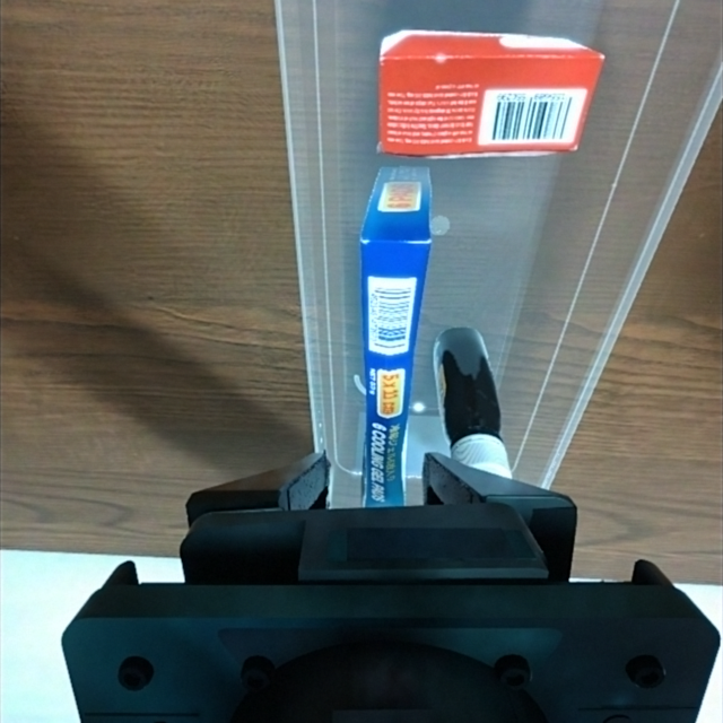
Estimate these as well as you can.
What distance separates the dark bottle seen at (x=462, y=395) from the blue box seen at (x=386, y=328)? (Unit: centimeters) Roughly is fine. 9
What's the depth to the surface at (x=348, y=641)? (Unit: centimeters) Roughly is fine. 7
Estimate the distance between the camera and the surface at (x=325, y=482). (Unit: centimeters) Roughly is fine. 16
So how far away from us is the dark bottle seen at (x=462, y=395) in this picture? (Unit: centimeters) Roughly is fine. 25
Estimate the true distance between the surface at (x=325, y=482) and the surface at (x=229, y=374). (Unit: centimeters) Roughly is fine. 21
